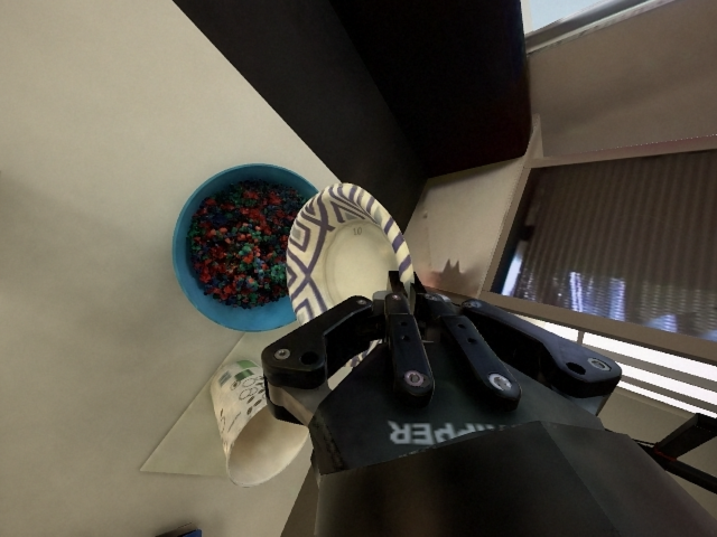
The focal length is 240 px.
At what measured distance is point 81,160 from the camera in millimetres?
195

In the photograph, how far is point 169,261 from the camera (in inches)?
9.69

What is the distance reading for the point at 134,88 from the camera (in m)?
0.210

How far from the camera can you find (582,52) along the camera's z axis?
63.6 cm

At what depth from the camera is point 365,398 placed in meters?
0.071

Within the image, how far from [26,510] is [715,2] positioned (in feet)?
4.258

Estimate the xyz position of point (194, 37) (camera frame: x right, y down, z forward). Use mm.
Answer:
(-159, -225, 232)

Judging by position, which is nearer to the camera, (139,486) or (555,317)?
(139,486)

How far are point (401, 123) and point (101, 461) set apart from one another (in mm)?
973

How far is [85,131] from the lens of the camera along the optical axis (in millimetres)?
194

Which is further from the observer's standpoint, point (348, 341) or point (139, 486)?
point (139, 486)

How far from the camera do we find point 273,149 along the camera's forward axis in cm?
30.1

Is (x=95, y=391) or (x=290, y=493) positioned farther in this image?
(x=290, y=493)

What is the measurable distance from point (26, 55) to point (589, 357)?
0.380 metres

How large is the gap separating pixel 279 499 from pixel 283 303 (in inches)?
14.04

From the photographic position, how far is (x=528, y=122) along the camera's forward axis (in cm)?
74.0

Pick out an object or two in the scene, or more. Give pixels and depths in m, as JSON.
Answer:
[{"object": "blue bowl", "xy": [185, 273], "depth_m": 0.212}]

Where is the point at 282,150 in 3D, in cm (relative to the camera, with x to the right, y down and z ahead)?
(-9.8, -15.3, 30.9)
